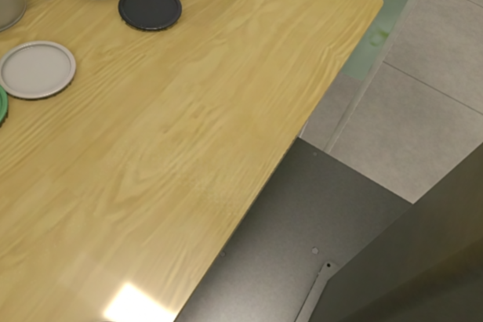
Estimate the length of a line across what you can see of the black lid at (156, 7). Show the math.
Real size ≈ 8.6 cm
Edge pixels: (117, 7), (181, 7)
Apparent size = 181 - 117 = 64 px
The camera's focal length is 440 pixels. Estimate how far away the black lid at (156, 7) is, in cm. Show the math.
Distance = focal length · real size / apparent size = 440 · 8.6 / 64 = 59.1 cm
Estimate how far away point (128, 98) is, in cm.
53.0
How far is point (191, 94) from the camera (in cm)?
54.8
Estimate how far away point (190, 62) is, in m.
0.58
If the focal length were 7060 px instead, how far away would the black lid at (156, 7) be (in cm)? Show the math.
Distance = focal length · real size / apparent size = 7060 · 8.6 / 64 = 948.7 cm
